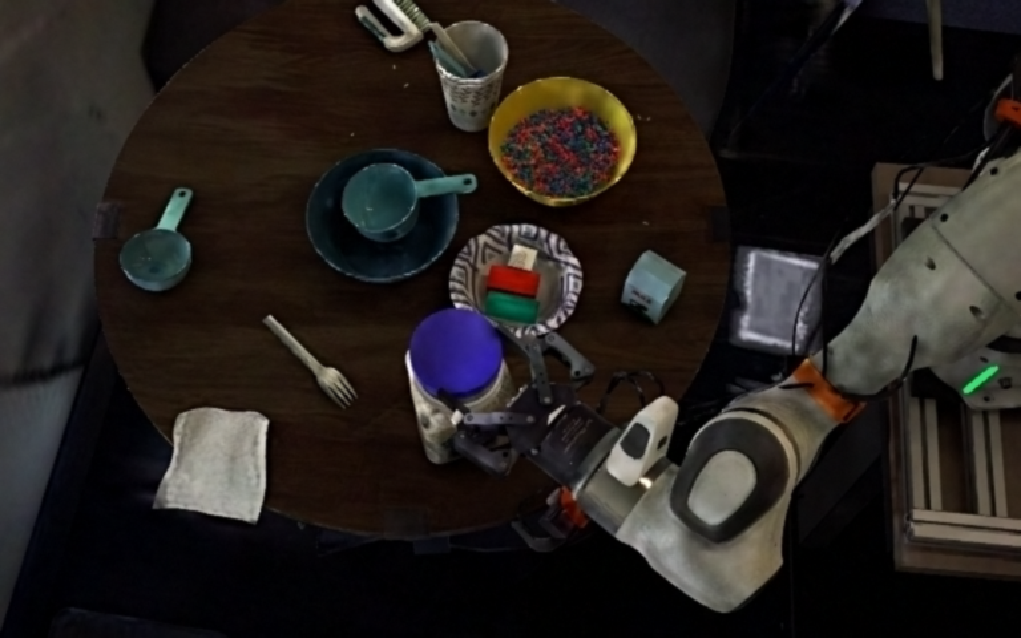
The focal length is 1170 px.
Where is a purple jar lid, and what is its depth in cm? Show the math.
Location: (440, 348)
Edges: (409, 353), (502, 353)
Size in the image = 502 - 409 = 93 px
True size: about 9.1 cm
Depth = focal length * true size / size in the image = 1170 * 9.1 / 93 = 114.5 cm
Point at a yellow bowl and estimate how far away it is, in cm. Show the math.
Location: (535, 103)
Edges: (514, 91), (610, 187)
Size in the image = sqrt((610 - 514)^2 + (187 - 91)^2) = 136 px
True size: about 16.7 cm
Depth = focal length * true size / size in the image = 1170 * 16.7 / 136 = 143.7 cm
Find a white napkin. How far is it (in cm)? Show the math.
Location: (226, 453)
Edges: (206, 512), (223, 409)
Size in the image = sqrt((223 - 206)^2 + (512 - 409)^2) = 104 px
True size: about 11.6 cm
Depth = focal length * true size / size in the image = 1170 * 11.6 / 104 = 130.5 cm
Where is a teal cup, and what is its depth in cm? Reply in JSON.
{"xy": [371, 210], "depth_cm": 142.9}
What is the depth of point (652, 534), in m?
1.05
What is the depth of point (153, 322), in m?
1.37
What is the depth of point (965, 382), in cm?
152.4
